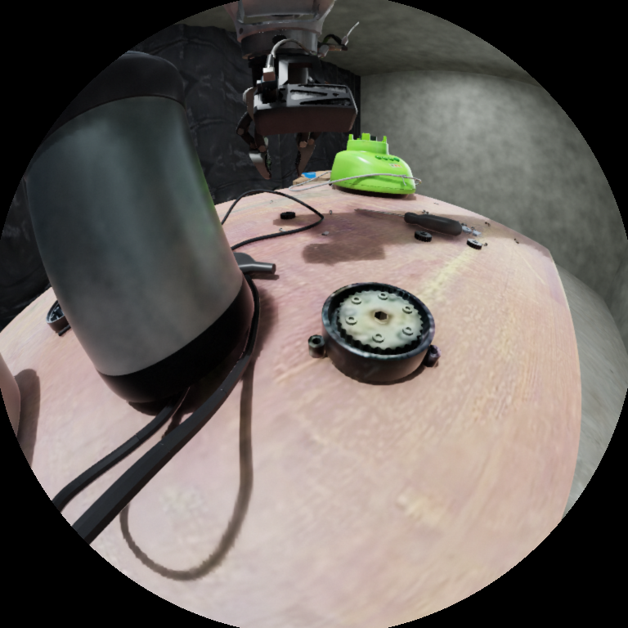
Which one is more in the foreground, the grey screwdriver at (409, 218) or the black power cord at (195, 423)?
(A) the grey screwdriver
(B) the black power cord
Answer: B
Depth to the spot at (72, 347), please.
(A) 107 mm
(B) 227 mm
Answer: A
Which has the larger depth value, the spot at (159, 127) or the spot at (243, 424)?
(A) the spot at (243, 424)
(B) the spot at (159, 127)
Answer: A
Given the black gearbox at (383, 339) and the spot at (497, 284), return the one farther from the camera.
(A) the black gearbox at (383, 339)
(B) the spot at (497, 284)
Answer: B
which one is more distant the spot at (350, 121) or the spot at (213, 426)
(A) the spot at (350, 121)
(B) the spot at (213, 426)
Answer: A
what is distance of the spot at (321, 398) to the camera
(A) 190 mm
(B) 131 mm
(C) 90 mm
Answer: C
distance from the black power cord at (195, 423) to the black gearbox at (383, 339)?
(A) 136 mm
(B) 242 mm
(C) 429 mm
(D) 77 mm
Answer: D
